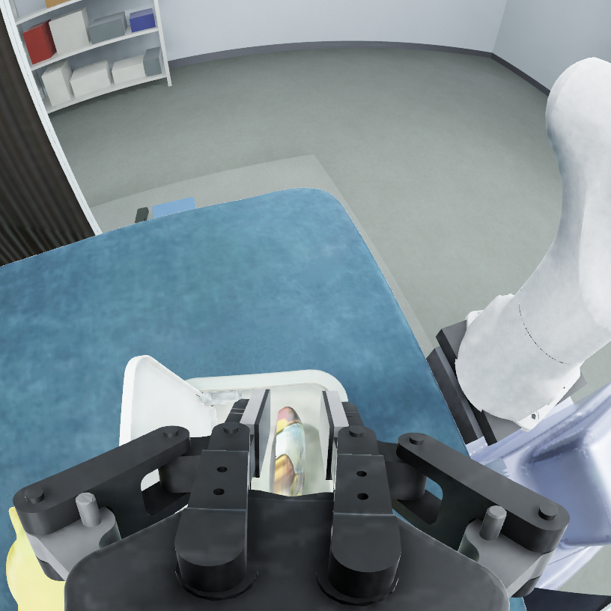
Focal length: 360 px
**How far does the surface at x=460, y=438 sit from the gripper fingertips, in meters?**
about 0.354 meters

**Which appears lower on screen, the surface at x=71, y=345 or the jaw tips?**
the jaw tips

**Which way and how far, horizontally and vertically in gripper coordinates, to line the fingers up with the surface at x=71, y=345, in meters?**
left 0.329 meters, down 0.056 meters

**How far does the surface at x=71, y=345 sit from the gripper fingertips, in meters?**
about 0.449 meters

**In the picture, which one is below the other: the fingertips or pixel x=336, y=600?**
pixel x=336, y=600

